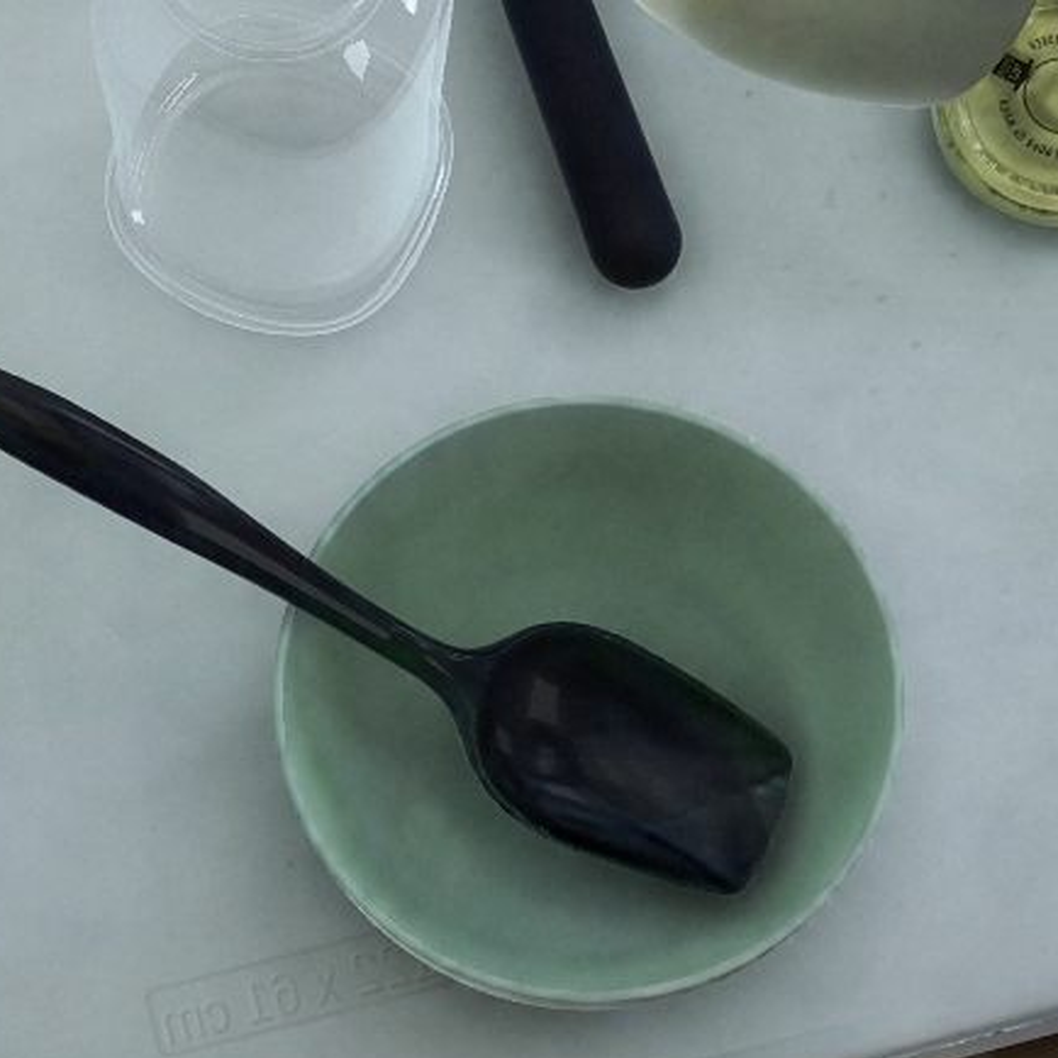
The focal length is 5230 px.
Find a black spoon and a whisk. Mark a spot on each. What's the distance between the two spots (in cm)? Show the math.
Black spoon: pixel (693, 815), depth: about 128.0 cm
Whisk: pixel (639, 210), depth: about 132.0 cm
Offset in the image plane: about 15.1 cm
Depth offset = 132.0 - 128.0 = 4.0 cm
Straight-line distance = sqrt(offset in the image plane^2 + depth offset^2) = sqrt(15.1^2 + 4.0^2) = 15.6 cm
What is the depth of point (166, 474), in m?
1.209
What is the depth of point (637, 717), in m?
1.281
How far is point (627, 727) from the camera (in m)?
1.281
